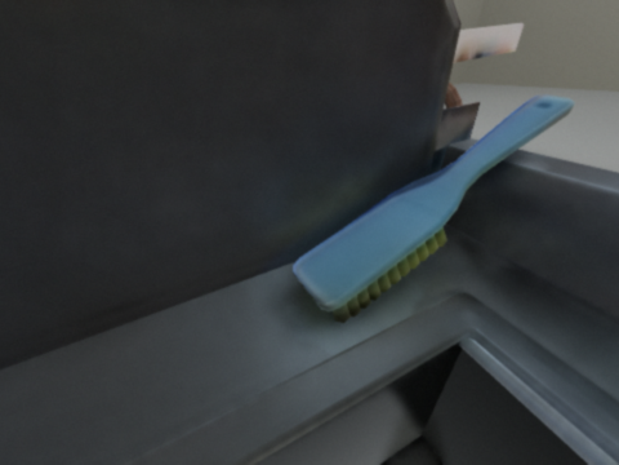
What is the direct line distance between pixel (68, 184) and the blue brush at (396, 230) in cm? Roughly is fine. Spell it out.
seventeen centimetres
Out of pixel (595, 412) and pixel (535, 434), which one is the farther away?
pixel (535, 434)
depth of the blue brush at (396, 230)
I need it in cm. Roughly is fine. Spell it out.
seventeen centimetres
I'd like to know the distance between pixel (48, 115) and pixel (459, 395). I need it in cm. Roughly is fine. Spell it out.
twenty-seven centimetres
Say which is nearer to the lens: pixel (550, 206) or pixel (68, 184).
pixel (68, 184)
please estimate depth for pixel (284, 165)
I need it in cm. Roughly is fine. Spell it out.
sixteen centimetres
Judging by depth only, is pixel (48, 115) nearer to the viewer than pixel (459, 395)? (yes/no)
yes
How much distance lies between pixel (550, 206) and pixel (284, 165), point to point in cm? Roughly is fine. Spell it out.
seventeen centimetres
